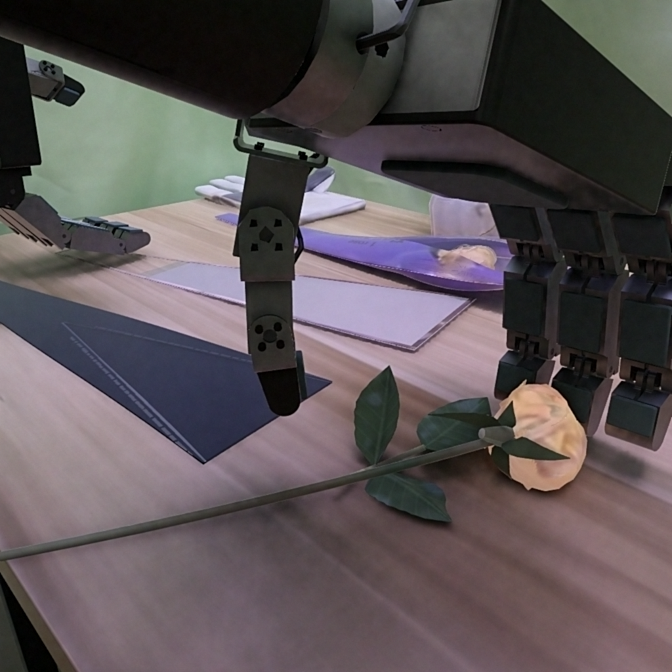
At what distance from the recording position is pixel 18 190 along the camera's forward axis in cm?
53.4

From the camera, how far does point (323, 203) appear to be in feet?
2.690

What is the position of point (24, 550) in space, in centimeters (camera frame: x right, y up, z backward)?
(-13.6, -9.4, -27.3)

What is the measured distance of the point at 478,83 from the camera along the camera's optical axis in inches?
5.95

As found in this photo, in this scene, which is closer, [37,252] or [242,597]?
[242,597]

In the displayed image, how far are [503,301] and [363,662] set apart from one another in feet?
0.674

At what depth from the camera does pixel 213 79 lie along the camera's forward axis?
5.50 inches

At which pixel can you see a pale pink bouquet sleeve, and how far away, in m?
[320,296], 0.544 m

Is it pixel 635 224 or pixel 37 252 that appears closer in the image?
pixel 635 224

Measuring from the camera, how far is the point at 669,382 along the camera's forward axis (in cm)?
30.3

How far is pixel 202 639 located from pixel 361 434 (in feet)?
0.439

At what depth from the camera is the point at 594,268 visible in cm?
31.6

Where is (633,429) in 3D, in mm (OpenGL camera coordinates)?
(147, -46, -309)

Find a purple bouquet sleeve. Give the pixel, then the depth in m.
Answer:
(455, 258), 0.542 m

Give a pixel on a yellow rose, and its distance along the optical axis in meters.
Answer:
[521,441], 0.312 meters

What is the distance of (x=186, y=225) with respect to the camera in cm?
77.0

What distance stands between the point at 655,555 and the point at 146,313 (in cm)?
40.3

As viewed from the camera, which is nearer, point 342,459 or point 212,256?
point 342,459

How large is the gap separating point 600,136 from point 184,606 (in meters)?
0.228

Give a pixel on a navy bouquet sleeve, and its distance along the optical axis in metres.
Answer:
[174, 373], 0.421 metres

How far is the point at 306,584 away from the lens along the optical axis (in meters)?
0.260
